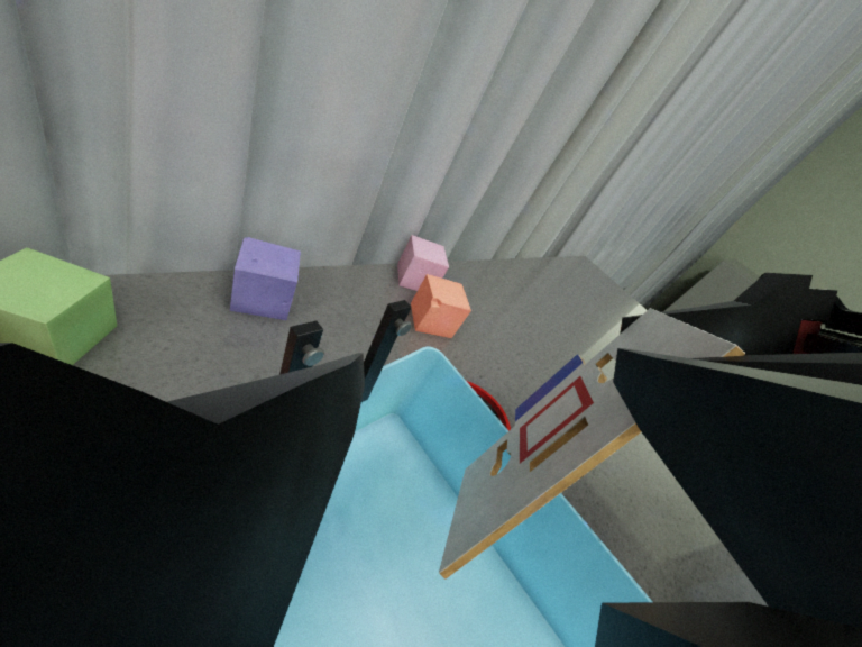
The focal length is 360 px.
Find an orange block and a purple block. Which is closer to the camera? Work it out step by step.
Orange block: pixel (447, 299), depth ≈ 49.8 cm
Purple block: pixel (271, 264), depth ≈ 39.2 cm
Comparison: 39.2 < 49.8
Closer: purple block
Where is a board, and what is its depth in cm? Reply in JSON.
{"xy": [560, 408], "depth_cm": 16.7}
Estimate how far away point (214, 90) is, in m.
0.31
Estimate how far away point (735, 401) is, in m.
0.06
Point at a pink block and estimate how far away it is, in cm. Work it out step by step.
Pixel: (430, 256)
Edges: (414, 289), (431, 241)
Span in pixels = √((431 - 414)² + (289 - 241)²) = 51 px
True span ≈ 8.4 cm
Distance from the camera = focal length × true span / span in pixels = 360 × 8.4 / 51 = 59.3 cm
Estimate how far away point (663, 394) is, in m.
0.08
